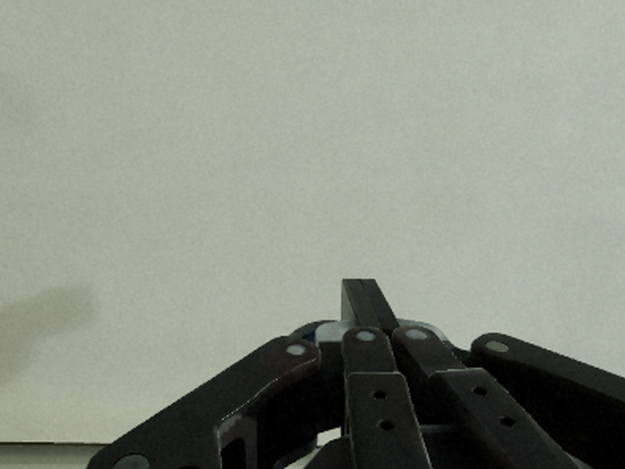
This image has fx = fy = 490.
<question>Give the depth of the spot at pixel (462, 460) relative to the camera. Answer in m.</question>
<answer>Around 0.091 metres</answer>
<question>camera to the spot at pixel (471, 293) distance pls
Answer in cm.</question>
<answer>Around 28.3 centimetres</answer>
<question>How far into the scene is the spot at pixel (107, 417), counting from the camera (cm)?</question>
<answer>Around 29.3 centimetres</answer>
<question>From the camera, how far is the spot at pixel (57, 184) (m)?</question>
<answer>Around 0.250 metres</answer>
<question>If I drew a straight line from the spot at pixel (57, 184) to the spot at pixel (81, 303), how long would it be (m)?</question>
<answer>Around 0.069 metres</answer>
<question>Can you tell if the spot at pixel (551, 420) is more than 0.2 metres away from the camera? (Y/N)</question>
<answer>N</answer>
